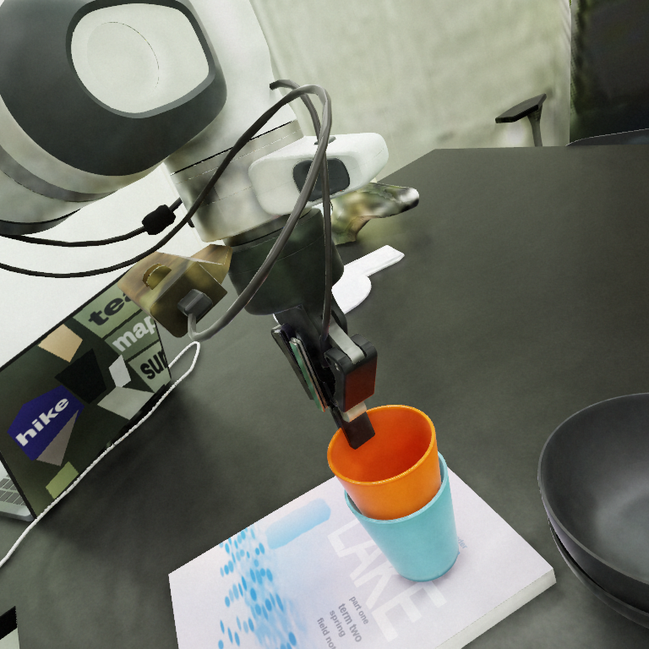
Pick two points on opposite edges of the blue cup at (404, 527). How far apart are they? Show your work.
Physical size: about 6.3 cm
Opposite edges: (373, 540), (453, 508)
Size in pixels = sqrt((453 - 373)^2 + (540 - 508)^2) = 86 px
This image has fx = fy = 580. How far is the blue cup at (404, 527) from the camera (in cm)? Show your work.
Distance = focal length * physical size / size in pixels = 580 * 6.3 / 86 = 42.5 cm
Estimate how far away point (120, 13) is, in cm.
25.4
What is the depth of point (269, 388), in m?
0.80
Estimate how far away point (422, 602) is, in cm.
42.8
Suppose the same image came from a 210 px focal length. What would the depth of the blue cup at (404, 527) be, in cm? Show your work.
Distance = focal length * physical size / size in pixels = 210 * 6.3 / 86 = 15.4 cm
